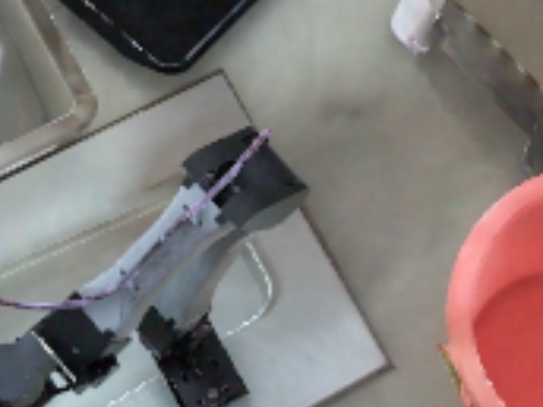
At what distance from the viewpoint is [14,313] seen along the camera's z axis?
237.4 centimetres

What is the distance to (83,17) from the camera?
2.352 m

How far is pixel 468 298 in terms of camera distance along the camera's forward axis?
199.1 centimetres

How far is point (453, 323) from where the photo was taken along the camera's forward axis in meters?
1.984

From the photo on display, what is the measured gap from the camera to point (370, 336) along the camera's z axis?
7.447 ft

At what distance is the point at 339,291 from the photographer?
228.6 cm

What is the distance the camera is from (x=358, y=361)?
2.260 meters

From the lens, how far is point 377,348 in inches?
89.17

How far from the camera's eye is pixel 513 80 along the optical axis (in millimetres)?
2210
